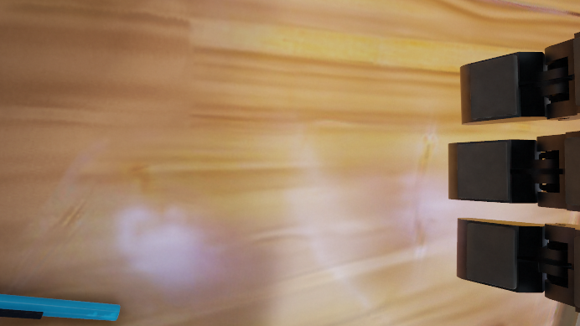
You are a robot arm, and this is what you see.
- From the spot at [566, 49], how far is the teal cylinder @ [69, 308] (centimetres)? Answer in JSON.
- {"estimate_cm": 28.4}
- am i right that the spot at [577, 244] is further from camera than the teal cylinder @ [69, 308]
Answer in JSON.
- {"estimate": false}
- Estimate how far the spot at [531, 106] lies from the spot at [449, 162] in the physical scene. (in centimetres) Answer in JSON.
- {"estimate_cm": 4.4}
